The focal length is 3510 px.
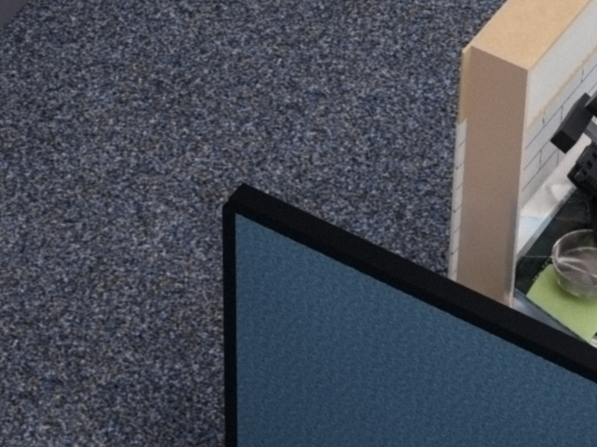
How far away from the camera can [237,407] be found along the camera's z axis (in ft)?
14.934

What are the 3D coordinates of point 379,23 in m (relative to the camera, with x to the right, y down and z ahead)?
(0.127, -0.316, 5.527)

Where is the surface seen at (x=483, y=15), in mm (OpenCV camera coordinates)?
(293, -329, 5541)

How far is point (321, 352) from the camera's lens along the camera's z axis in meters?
4.369

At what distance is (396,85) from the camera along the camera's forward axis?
17.816ft

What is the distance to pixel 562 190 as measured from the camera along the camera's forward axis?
14.894 ft

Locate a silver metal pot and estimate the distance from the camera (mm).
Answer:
(581, 279), 4386 mm

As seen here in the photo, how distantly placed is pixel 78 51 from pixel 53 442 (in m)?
0.795

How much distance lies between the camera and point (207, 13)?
554.0 cm

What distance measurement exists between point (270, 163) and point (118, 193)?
236mm

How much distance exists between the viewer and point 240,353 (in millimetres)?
4471

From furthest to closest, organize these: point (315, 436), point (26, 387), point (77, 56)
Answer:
point (77, 56) > point (26, 387) > point (315, 436)

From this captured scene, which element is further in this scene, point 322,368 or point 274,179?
point 274,179

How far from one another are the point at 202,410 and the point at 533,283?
725mm

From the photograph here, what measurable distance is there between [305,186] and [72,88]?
0.416 meters

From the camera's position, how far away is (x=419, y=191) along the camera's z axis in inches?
207.64

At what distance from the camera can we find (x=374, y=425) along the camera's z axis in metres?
4.405
